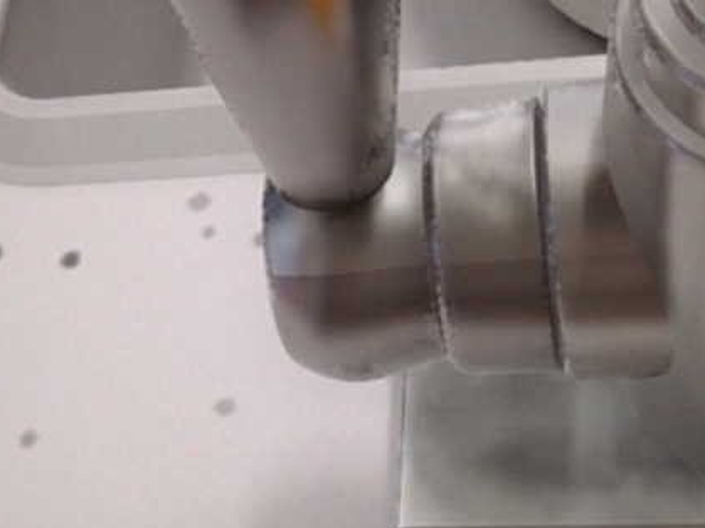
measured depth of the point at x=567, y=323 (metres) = 0.172
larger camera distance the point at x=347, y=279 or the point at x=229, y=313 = point at x=229, y=313
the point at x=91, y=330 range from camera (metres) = 0.237
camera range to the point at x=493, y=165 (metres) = 0.173
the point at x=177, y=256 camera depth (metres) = 0.242
